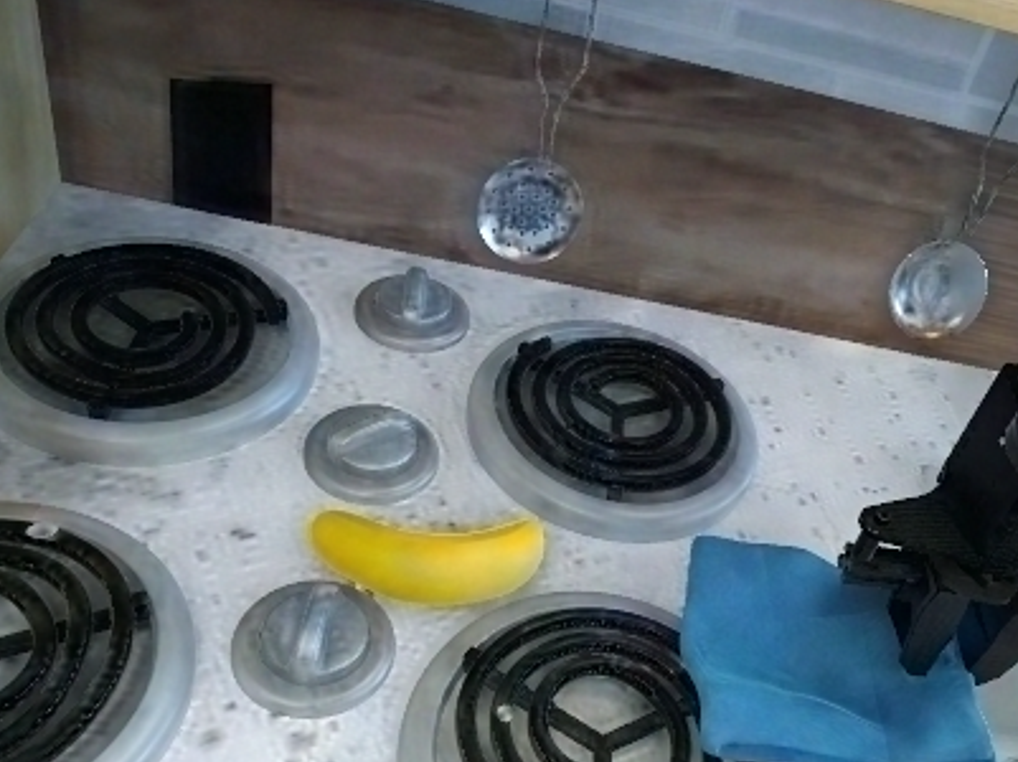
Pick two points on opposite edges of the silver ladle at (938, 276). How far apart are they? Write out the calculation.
Physical size ≈ 5.2 cm
Edge pixels: (938, 241), (938, 340)
Size in pixels = 340 - 241 = 99 px
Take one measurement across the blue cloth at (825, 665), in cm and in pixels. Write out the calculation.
Physical size ≈ 10.3 cm
Edge pixels: (680, 636), (977, 697)
Size in pixels = √((977 - 680)² + (697 - 636)²) = 303 px
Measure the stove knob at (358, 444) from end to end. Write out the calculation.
Physical size ≈ 3.4 cm
Edge pixels: (328, 444), (415, 444)
Size in pixels = 415 - 328 = 87 px
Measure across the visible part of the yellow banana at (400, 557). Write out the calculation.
Physical size ≈ 8.0 cm
Edge pixels: (315, 553), (538, 564)
Size in pixels = √((538 - 315)² + (564 - 553)²) = 223 px
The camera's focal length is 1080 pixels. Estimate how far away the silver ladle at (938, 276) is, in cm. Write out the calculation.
Distance = focal length × physical size / size in pixels = 1080 × 5.2 / 99 = 56.7 cm
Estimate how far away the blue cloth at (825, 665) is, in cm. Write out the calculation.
Distance = focal length × physical size / size in pixels = 1080 × 10.3 / 303 = 36.7 cm
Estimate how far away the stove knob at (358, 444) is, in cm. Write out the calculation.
Distance = focal length × physical size / size in pixels = 1080 × 3.4 / 87 = 42.2 cm
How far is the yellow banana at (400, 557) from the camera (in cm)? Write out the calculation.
Distance = focal length × physical size / size in pixels = 1080 × 8.0 / 223 = 38.7 cm
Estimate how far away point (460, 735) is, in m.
0.345
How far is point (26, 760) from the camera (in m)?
0.306
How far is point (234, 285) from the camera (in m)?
0.473
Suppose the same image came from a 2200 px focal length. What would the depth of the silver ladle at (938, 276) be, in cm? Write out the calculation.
Distance = focal length × physical size / size in pixels = 2200 × 5.2 / 99 = 115.6 cm
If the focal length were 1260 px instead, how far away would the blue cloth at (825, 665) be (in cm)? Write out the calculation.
Distance = focal length × physical size / size in pixels = 1260 × 10.3 / 303 = 42.8 cm
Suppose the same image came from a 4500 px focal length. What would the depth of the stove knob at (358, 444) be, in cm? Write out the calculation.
Distance = focal length × physical size / size in pixels = 4500 × 3.4 / 87 = 175.9 cm
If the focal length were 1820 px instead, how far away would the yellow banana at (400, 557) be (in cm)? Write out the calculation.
Distance = focal length × physical size / size in pixels = 1820 × 8.0 / 223 = 65.3 cm
